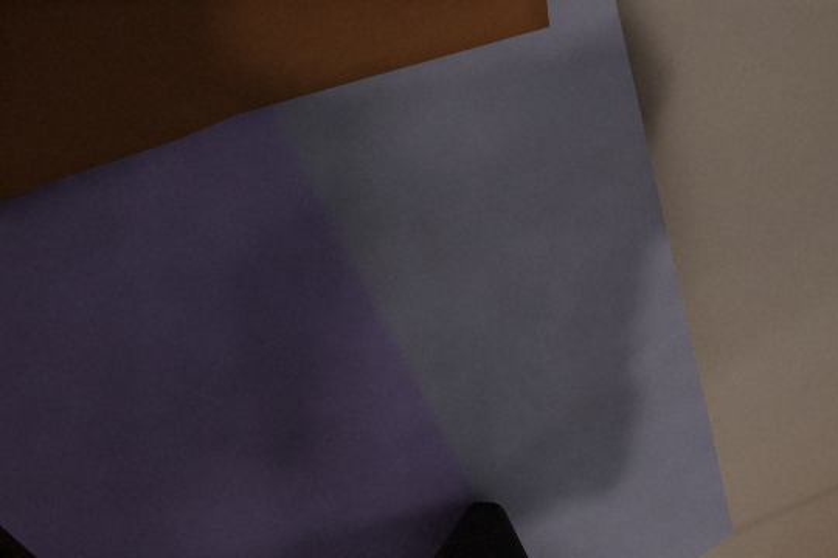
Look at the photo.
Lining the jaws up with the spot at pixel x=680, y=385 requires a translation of 0.029 m to the right and 0.016 m up.
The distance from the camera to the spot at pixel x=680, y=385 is 0.120 m.
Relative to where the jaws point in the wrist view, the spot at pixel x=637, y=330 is 0.027 m up.
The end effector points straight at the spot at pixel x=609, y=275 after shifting 0.016 m to the right and 0.037 m up.
